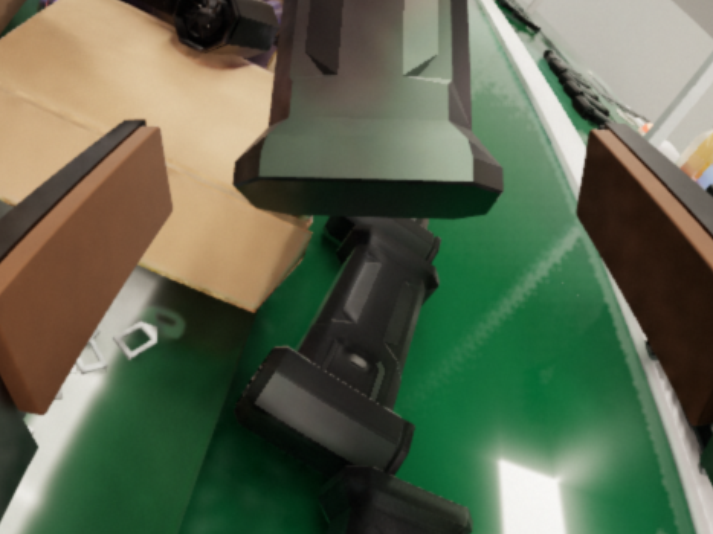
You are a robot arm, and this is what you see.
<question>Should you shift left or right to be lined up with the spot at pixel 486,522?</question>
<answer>right</answer>
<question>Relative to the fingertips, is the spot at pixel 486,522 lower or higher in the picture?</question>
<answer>lower</answer>
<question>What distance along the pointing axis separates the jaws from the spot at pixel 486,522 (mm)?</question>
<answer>71</answer>
